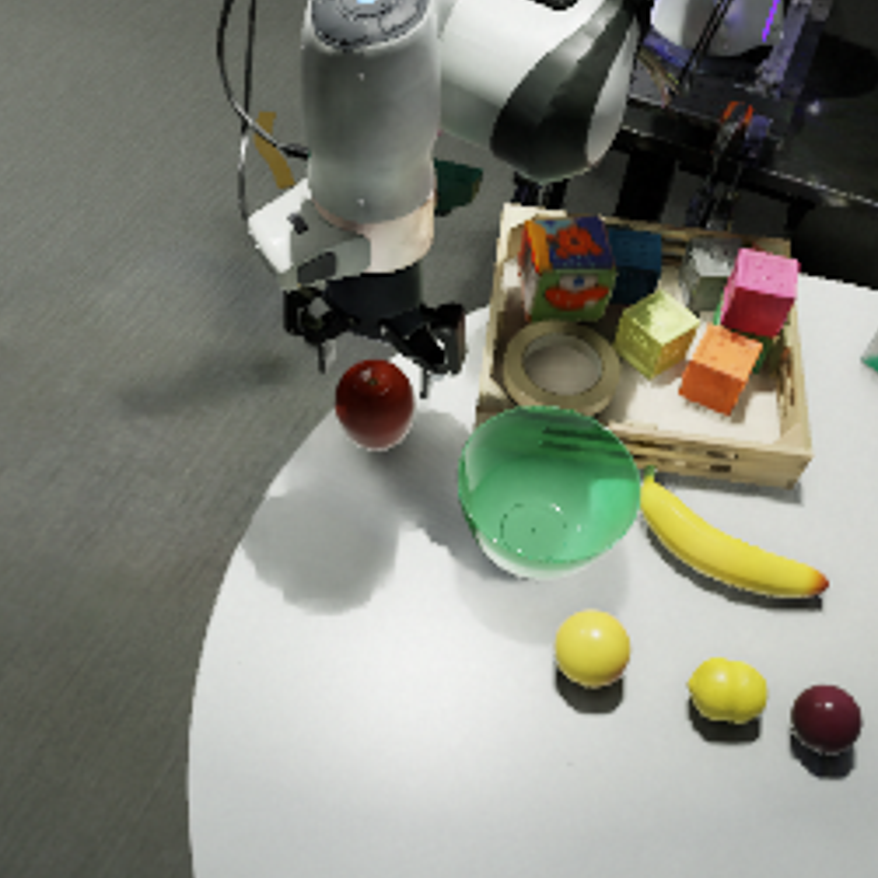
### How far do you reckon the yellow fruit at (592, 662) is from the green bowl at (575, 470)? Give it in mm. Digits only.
190

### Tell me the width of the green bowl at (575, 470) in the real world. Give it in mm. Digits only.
149

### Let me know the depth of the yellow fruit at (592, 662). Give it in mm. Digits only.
717

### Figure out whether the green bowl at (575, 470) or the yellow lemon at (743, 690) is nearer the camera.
yellow lemon

